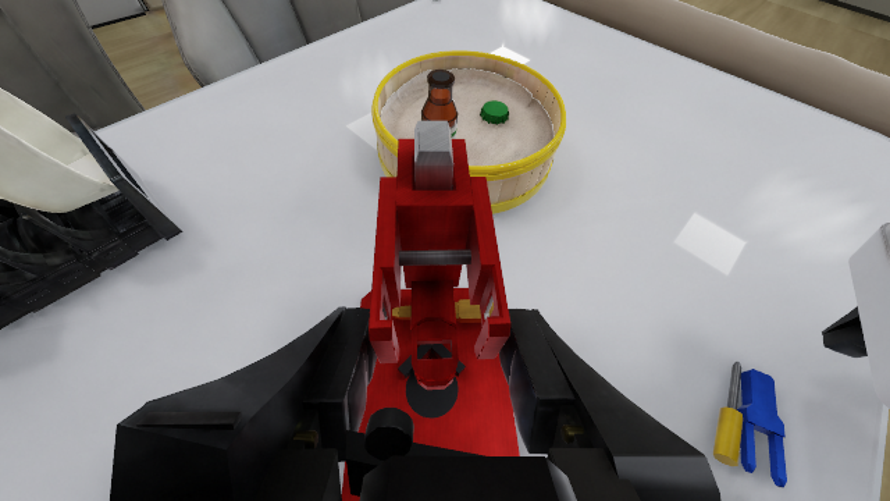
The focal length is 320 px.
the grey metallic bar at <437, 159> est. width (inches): 0.5
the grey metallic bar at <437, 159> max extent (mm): 25
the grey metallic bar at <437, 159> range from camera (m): 0.114
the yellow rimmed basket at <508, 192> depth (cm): 33.2
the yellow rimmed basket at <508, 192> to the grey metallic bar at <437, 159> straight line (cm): 23.0
